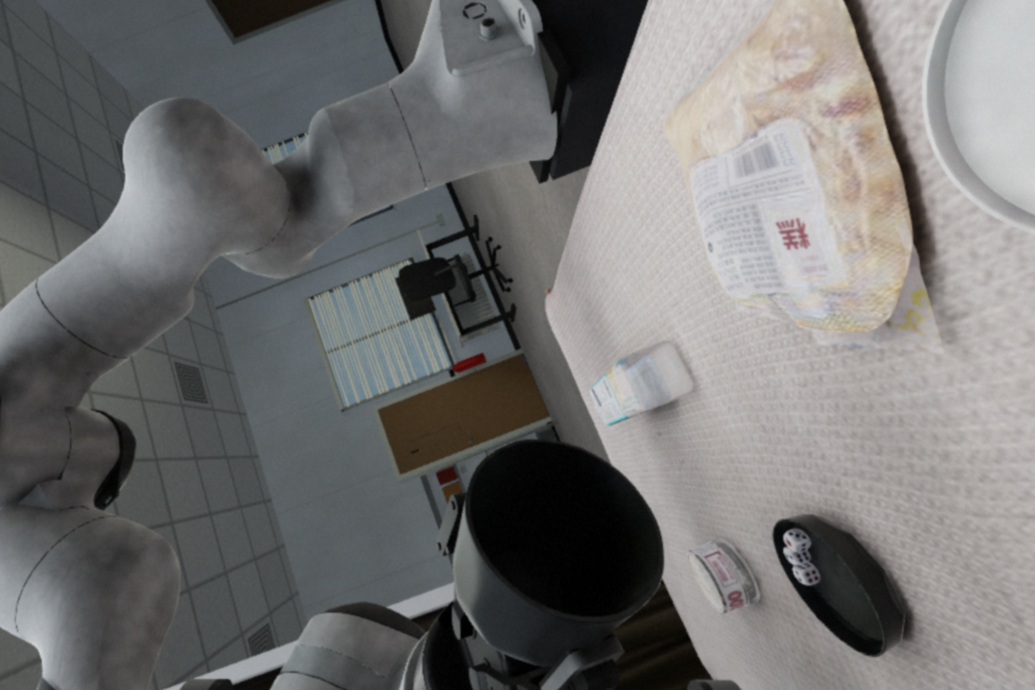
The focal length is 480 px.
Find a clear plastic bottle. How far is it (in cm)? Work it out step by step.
Position in the image: (641, 383)
Opposite edges: (628, 354), (650, 409)
Apparent size = √((650 - 628)² + (409 - 354)²) = 59 px
Actual size ≈ 5.0 cm
Depth = focal length · actual size / apparent size = 480 · 5.0 / 59 = 40.7 cm
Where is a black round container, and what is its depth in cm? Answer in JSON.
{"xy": [558, 576], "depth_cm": 22.8}
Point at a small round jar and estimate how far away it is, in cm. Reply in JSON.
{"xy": [723, 589], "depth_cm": 43.3}
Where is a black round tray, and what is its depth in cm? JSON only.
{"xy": [851, 602], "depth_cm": 29.5}
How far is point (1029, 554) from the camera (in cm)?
18.6
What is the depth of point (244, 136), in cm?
43.0
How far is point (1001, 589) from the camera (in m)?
0.203
